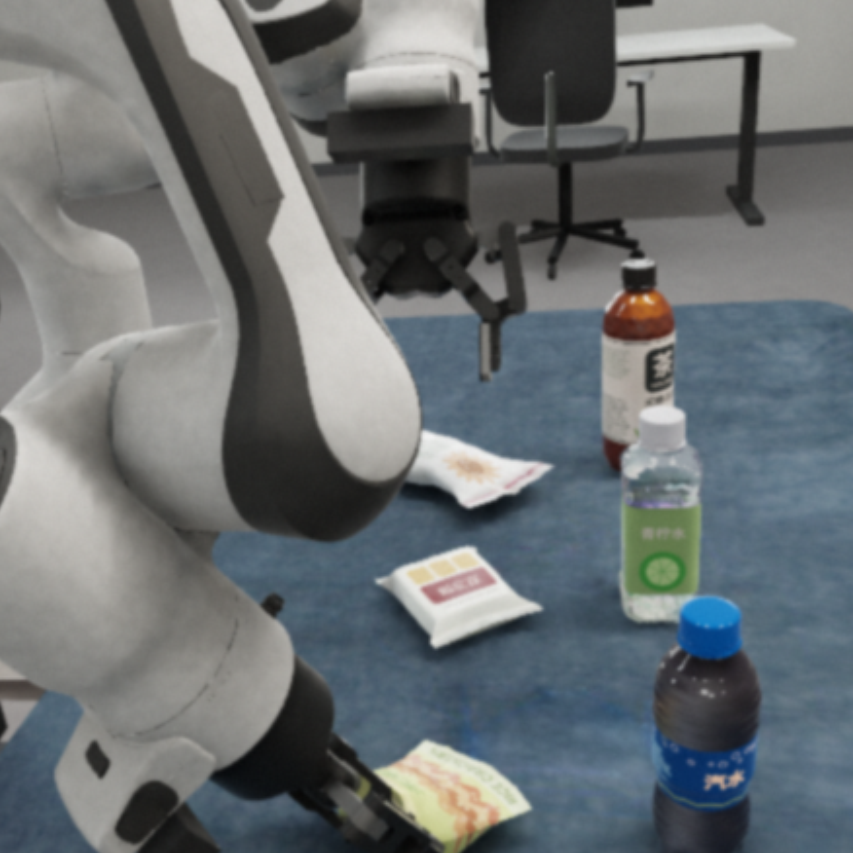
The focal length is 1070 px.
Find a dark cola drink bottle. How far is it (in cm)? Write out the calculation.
Pixel: (715, 727)
Endpoints: (652, 754), (755, 762)
Apparent span = √((755 − 652)² + (762 − 754)²) = 103 px
Real span ≈ 5.3 cm
Depth = focal length × real span / apparent span = 1070 × 5.3 / 103 = 55.1 cm
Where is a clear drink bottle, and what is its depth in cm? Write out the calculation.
Pixel: (665, 546)
Endpoints: (621, 533), (701, 533)
Apparent span = 701 − 621 = 80 px
Real span ≈ 5.7 cm
Depth = focal length × real span / apparent span = 1070 × 5.7 / 80 = 76.2 cm
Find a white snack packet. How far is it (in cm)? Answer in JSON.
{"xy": [466, 593], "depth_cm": 83.6}
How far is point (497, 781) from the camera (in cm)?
65.6
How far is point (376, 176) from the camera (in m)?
0.708
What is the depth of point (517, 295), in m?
0.710
